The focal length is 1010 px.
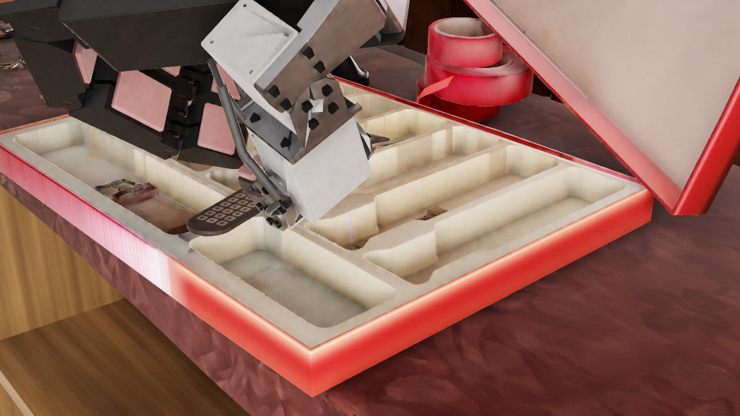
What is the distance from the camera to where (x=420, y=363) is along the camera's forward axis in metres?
0.425

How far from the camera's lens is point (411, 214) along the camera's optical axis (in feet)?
1.798

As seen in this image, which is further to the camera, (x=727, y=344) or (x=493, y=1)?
(x=493, y=1)

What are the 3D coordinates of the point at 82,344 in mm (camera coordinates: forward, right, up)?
(1043, -296, -140)

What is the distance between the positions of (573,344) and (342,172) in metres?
0.130

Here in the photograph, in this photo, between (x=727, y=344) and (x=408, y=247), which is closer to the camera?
(x=727, y=344)

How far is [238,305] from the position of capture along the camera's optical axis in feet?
1.400

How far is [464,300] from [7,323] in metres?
0.734

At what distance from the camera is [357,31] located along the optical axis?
345mm

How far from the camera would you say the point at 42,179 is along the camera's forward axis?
0.559 m

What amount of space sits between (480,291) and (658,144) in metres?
0.158

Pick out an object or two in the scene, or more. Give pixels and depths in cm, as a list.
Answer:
- long dark watch band (221, 212): 50.6 cm
- red roll (452, 40): 64.9 cm

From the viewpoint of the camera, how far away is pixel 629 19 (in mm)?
568

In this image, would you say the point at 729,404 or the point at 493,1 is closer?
the point at 729,404

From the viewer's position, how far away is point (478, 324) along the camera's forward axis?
0.452 metres

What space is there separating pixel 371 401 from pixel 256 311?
62 mm

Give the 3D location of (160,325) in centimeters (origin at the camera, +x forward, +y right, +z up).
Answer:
(53.5, -11.1, -6.2)

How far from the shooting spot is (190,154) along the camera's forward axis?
50.8 cm
